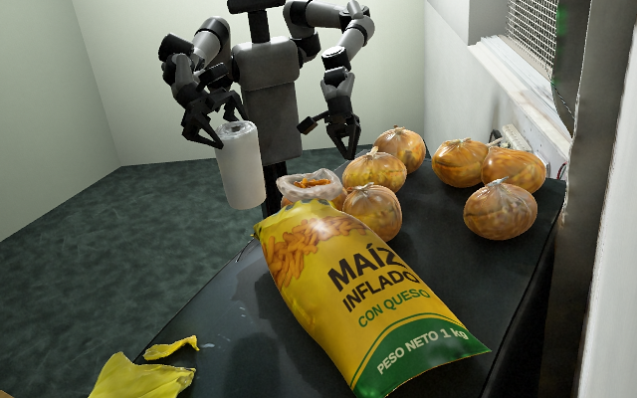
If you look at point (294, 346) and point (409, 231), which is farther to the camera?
point (409, 231)

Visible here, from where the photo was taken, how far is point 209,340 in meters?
1.091

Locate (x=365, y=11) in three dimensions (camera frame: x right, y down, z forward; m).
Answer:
(0.132, -0.524, 1.580)

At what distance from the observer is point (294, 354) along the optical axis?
1038mm

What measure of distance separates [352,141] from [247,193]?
29.2cm

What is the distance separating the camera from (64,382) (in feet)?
8.025

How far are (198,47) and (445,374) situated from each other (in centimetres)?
107.4

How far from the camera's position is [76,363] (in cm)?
253.9

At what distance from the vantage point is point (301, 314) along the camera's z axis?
3.398 ft

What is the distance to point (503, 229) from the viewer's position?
1237 mm

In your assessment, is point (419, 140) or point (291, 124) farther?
point (291, 124)

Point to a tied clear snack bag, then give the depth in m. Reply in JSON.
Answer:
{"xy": [466, 170], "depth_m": 1.448}

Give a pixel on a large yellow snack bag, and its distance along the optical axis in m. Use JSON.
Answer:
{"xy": [344, 297], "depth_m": 1.022}

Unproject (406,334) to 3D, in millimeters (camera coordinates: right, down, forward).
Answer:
(147, 226, 943)

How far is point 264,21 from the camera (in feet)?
5.689

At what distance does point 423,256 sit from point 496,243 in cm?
17.0

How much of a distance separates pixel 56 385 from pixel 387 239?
186.9 centimetres

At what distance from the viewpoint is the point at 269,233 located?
121.2 centimetres

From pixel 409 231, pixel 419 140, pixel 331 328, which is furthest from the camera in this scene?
pixel 419 140
